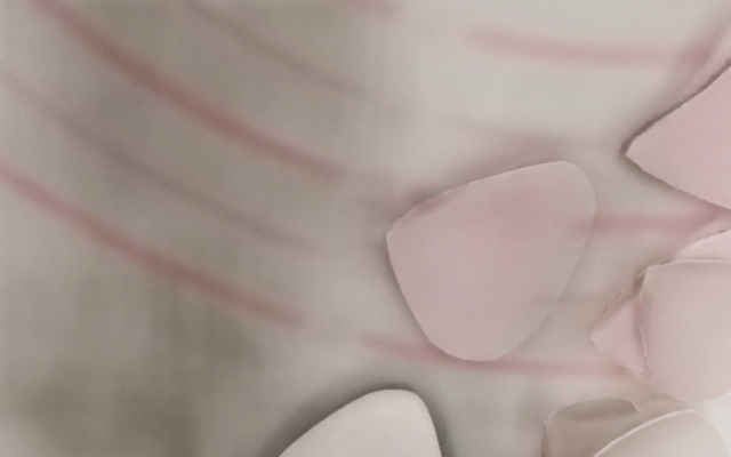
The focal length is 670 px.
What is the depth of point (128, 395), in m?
0.11
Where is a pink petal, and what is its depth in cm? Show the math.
Position in the image: (463, 290)
Opposite edges: (406, 301), (590, 227)
Apparent span = sqrt((590 - 406)^2 + (301 - 227)^2) = 198 px
Physical span ≈ 3.0 cm
Depth = focal length * physical span / apparent span = 670 * 3.0 / 198 = 10.2 cm
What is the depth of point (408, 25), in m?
0.09
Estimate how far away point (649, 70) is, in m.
0.10
